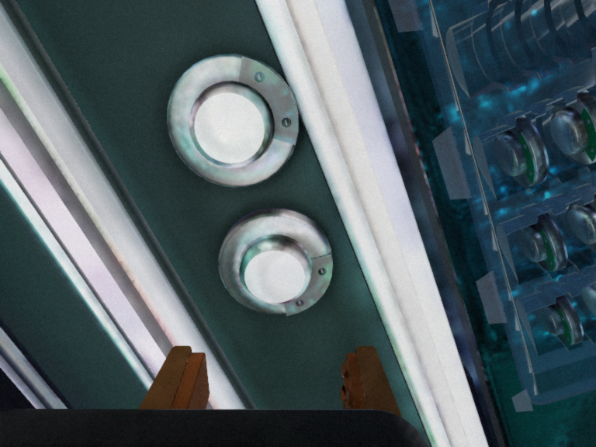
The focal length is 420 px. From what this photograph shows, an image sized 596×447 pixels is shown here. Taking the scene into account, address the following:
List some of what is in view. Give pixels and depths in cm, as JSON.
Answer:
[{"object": "round stepped disc", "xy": [523, 154], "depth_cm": 17.8}]

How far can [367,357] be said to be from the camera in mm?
88

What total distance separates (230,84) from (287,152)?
22 millimetres

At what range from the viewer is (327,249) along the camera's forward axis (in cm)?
11.8

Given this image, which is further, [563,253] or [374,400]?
[563,253]

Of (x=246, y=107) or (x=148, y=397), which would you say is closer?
(x=148, y=397)

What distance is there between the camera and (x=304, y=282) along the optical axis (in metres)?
0.116

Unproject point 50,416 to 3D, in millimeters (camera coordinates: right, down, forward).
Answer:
(-12, 9, 20)

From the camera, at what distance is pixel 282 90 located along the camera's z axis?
3.97 inches

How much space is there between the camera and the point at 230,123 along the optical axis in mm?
99

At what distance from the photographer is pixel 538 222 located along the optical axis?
19.3 cm

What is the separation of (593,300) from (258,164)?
7.98 inches

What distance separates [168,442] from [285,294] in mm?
100

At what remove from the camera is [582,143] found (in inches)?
6.94

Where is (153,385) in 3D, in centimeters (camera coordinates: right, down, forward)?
(-2.8, 3.1, 8.0)

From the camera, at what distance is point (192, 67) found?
0.327ft

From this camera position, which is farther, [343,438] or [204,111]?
[204,111]
